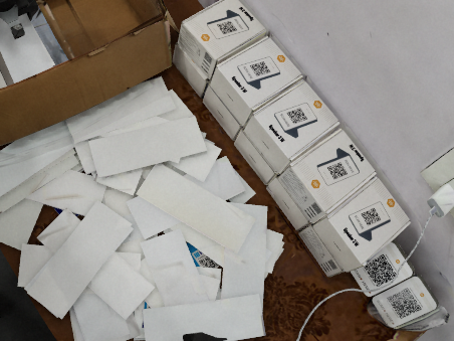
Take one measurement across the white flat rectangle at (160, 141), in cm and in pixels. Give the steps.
Real size ≈ 26.3 cm
Opposite edges: (93, 159), (200, 132)
Size in the image = √((200 - 93)² + (159 - 132)²) = 110 px
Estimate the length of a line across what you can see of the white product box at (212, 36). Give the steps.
Real size ≈ 18.2 cm
Opposite edges: (189, 56), (247, 9)
Size in the image = √((247 - 189)² + (56 - 9)²) = 75 px
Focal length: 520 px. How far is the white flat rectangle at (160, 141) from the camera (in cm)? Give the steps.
Distance = focal length · real size / size in the image = 520 · 26.3 / 110 = 124.3 cm
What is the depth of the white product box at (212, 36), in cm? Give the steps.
Distance = focal length · real size / size in the image = 520 · 18.2 / 75 = 126.2 cm
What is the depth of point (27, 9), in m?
1.13
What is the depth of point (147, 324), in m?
1.04
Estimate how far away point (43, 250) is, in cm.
108.6
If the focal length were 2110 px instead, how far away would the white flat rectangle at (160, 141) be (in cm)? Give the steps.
Distance = focal length · real size / size in the image = 2110 · 26.3 / 110 = 504.5 cm
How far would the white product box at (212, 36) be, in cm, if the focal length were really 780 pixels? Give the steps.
Distance = focal length · real size / size in the image = 780 · 18.2 / 75 = 189.3 cm
